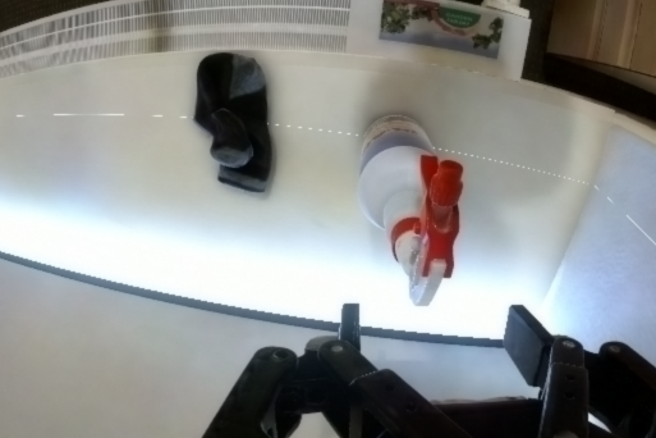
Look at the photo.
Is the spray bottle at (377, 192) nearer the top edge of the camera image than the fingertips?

yes

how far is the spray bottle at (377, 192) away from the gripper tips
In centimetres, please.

16.8

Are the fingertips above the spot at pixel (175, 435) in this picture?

yes

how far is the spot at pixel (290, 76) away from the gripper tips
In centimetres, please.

36.9

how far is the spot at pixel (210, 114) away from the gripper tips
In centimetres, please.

39.0

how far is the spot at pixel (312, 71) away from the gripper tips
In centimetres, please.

36.1

